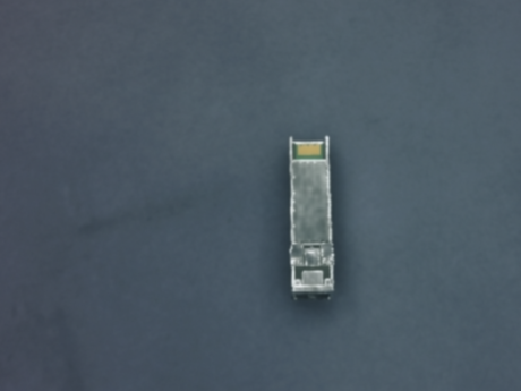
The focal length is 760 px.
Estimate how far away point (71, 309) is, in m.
0.244
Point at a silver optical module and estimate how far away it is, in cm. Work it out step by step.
Location: (308, 224)
Edge pixels: (310, 141), (312, 300)
Size in pixels = √((312 - 310)² + (300 - 141)²) = 159 px
Real size ≈ 5.6 cm
Distance from the camera = focal length · real size / size in pixels = 760 · 5.6 / 159 = 26.8 cm
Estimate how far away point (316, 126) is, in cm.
27.9
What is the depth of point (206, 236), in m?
0.258
